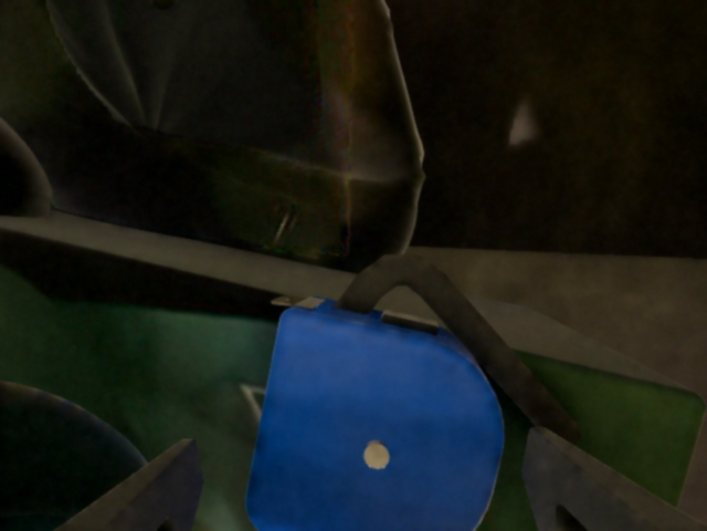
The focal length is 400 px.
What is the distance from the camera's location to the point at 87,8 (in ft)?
0.54

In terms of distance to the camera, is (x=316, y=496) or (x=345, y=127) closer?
(x=316, y=496)

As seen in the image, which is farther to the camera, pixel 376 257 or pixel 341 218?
pixel 376 257

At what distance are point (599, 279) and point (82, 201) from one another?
1.070 ft

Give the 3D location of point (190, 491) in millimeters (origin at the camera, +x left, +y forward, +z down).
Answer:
(35, 86, 49)

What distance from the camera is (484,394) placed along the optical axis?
9.0 centimetres

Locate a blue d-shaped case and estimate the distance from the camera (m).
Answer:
[358,456], 0.095 m

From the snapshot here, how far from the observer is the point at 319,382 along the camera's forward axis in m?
0.10

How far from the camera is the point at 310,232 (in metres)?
0.23

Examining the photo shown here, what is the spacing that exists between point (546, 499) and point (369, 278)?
63 millimetres

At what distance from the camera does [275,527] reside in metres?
0.10

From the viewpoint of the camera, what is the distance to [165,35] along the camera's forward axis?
0.544 ft

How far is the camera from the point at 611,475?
0.219ft

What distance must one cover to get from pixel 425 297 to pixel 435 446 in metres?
0.04

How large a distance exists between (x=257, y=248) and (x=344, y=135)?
0.09 meters

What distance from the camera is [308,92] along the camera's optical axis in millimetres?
172

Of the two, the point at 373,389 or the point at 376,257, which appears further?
the point at 376,257

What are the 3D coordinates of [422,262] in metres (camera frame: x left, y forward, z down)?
(-0.019, 0.109, -0.001)
